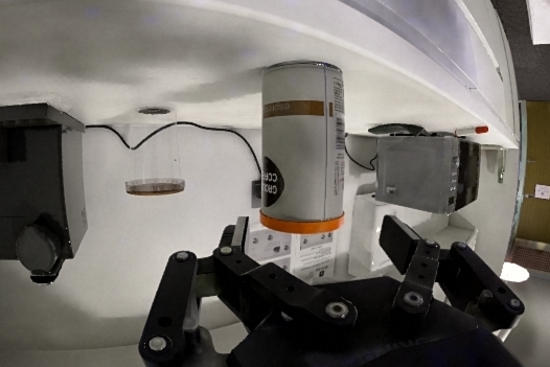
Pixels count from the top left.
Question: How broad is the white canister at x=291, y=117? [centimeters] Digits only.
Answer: 6.8

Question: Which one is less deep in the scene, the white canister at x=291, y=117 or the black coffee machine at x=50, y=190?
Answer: white canister

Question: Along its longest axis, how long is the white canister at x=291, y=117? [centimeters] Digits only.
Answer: 12.2

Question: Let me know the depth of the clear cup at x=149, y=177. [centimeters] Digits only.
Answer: 36.0

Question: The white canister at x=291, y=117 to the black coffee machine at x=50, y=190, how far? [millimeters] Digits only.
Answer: 362

